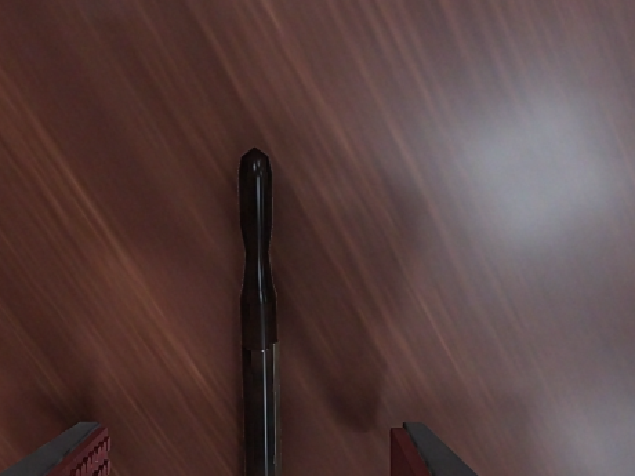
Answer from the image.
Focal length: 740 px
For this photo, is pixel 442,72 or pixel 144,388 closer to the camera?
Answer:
pixel 442,72
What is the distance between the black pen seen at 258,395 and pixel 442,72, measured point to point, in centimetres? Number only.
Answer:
8.5
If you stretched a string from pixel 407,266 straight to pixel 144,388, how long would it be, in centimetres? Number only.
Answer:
7.2
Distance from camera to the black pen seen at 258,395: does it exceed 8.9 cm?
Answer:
Yep.
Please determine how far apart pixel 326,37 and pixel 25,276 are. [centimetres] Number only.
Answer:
8.9
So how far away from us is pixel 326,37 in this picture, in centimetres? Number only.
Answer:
15.7
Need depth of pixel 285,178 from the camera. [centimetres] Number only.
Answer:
16.7
